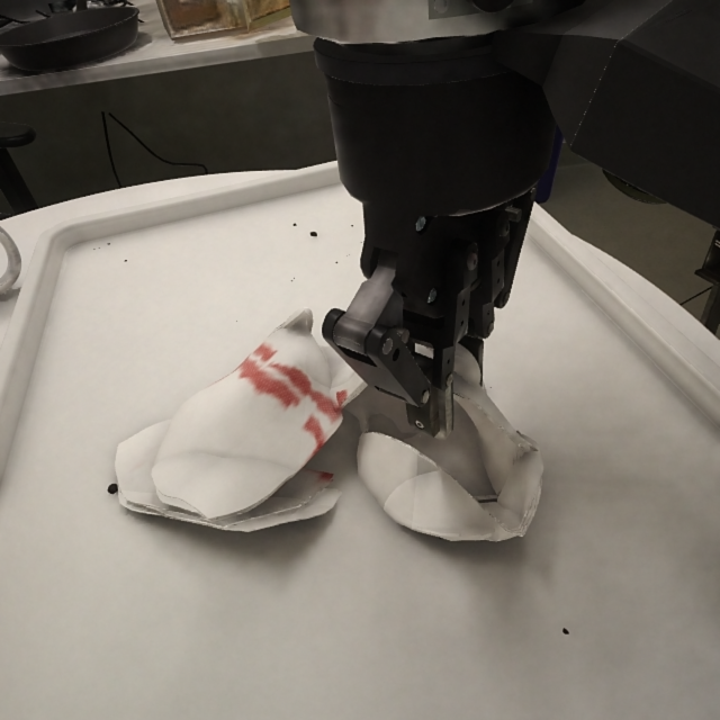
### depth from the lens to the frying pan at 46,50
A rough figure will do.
111 centimetres

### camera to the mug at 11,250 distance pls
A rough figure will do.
52 centimetres

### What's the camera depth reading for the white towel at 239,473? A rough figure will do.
30 centimetres

